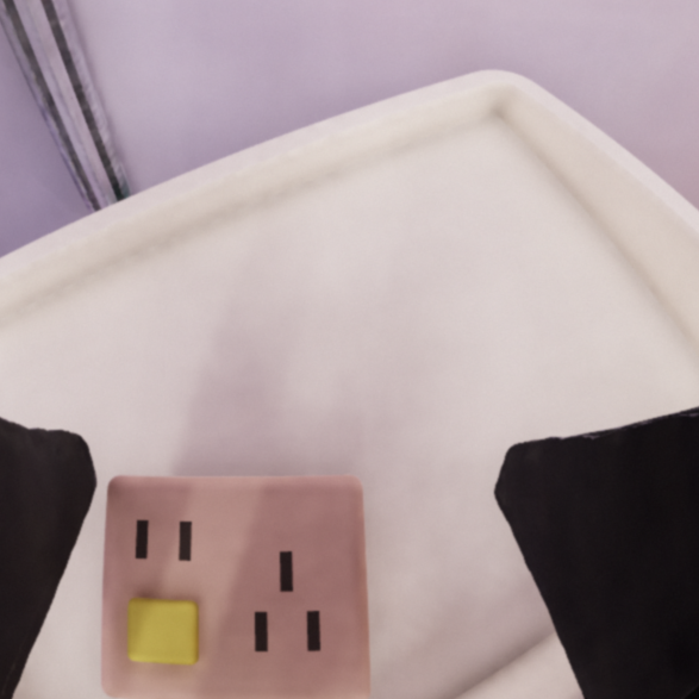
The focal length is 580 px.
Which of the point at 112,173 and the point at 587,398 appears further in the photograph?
the point at 112,173

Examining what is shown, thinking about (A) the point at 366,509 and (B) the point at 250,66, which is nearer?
(A) the point at 366,509

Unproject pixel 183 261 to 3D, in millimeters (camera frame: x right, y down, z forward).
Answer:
(-54, -29, 182)

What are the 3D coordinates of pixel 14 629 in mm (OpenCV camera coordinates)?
(-49, 43, 69)

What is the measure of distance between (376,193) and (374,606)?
13.6 centimetres

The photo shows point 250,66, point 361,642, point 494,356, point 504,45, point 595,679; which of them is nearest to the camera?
point 595,679

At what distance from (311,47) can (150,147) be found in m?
0.153

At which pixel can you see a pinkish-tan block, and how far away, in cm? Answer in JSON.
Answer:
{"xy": [180, 591], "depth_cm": 10.2}

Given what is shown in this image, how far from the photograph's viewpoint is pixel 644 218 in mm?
178

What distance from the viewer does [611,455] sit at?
73mm

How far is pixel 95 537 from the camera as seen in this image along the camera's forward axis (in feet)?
0.471

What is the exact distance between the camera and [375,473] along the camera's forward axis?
15.8cm

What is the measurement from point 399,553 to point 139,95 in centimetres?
30.4

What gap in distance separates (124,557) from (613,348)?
0.520ft

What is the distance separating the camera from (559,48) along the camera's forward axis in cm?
22.9

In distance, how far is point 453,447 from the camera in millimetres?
162

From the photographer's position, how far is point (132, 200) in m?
0.172

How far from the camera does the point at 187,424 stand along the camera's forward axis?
16.0cm
